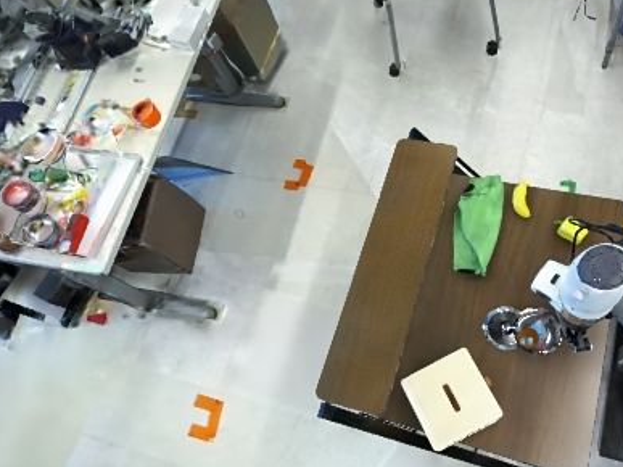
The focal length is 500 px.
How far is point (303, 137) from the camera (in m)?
2.301
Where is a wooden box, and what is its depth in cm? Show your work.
Location: (457, 384)
Edge pixels: (435, 362), (471, 434)
Apparent size = √((471 - 435)² + (434 - 362)²) = 80 px
True size ≈ 15.0 cm
Distance = focal length × true size / apparent size = 500 × 15.0 / 80 = 93.8 cm
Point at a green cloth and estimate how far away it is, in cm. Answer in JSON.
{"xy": [475, 245], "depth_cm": 117.2}
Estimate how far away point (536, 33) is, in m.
2.284
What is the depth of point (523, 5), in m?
2.359
